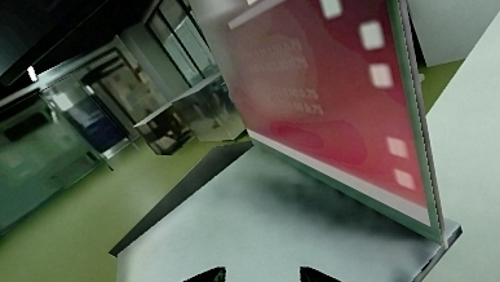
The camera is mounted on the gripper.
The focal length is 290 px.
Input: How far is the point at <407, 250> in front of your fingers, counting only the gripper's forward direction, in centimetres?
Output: Approximately 3.6 centimetres.
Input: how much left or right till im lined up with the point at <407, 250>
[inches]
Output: 3.9 inches to the right.
